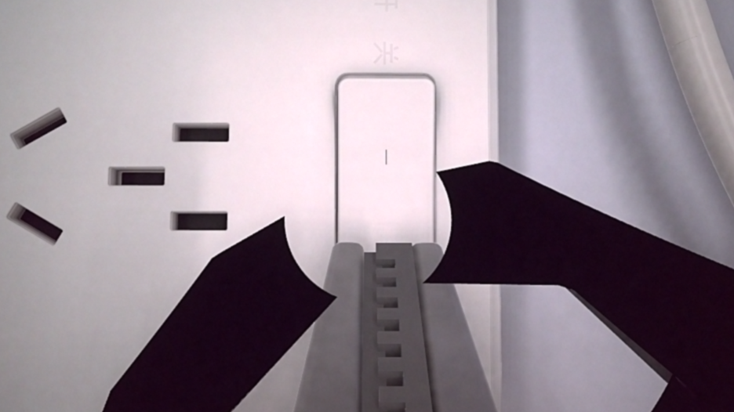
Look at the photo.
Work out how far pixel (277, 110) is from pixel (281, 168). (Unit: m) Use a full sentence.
As the crow flies, pixel (277, 110) to pixel (281, 168) is 0.009 meters.
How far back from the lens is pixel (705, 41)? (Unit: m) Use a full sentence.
From the viewpoint of this photo, pixel (705, 41) is 0.112 meters away.
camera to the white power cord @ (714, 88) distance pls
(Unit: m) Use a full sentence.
The distance from the camera to the white power cord @ (714, 88) is 0.111 meters.
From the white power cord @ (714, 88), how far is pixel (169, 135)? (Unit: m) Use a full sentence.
distance from the white power cord @ (714, 88) to pixel (169, 135) is roughly 0.080 meters
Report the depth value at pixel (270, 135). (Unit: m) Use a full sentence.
The estimated depth of pixel (270, 135) from the camera is 0.108 meters.
